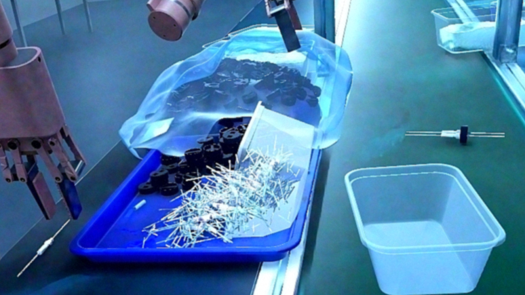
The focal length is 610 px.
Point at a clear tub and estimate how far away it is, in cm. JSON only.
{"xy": [447, 236], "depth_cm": 66.9}
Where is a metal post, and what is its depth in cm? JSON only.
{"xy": [502, 43], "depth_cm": 122.1}
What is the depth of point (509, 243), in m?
0.645
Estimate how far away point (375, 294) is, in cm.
59.2
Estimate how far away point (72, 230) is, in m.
0.783
